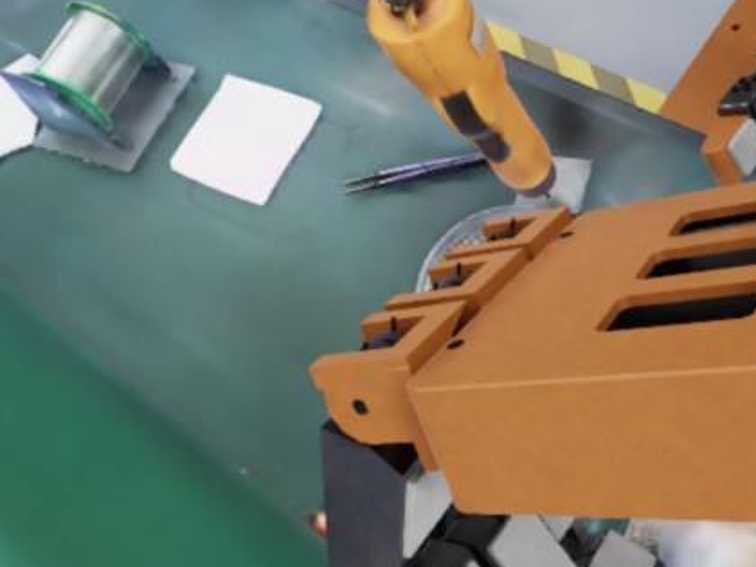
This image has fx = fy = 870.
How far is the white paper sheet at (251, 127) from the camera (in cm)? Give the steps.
Physical size ~ 8.9 cm
Opposite edges: (214, 187), (276, 88)
Size in pixels = sqrt((276 - 214)**2 + (187 - 88)**2) = 117 px
Distance from the camera = focal length * physical size / size in pixels = 870 * 8.9 / 117 = 66.2 cm
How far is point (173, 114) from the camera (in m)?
0.662
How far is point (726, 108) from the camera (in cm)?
47.3
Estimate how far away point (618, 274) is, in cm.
22.9
